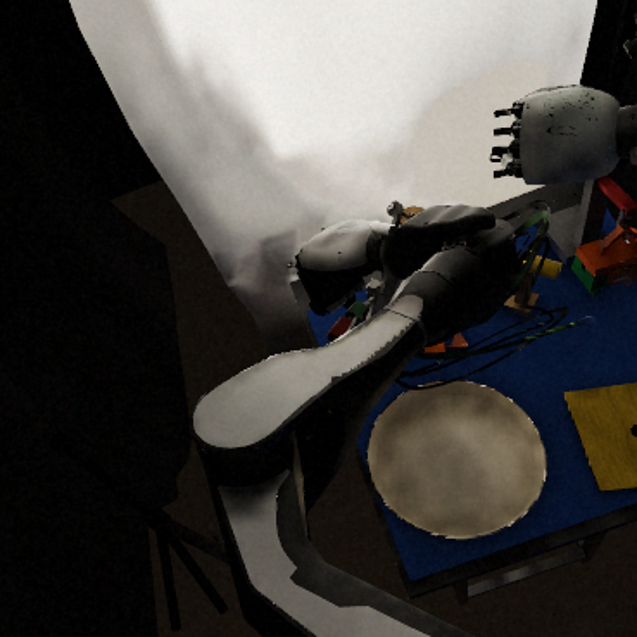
Question: Depth reading at the spot at pixel (494, 582)? I need it in metres. Number only.
Answer: 1.218

Question: So how far is the plate @ (480, 480) from the orange block @ (636, 264)? I need it in metres. Number only.
Answer: 0.338

Question: Range to the orange block @ (636, 264)? I need it in metres. Number only.
Answer: 0.739

Question: If you measured straight from the spot at pixel (568, 261) to the spot at pixel (309, 613) with a ruler, what would you get? I need it in metres. Number only.
Answer: 0.702

Question: need distance the spot at pixel (520, 489) to the spot at pixel (378, 289)
I need it in metres. Number only.
Answer: 0.280

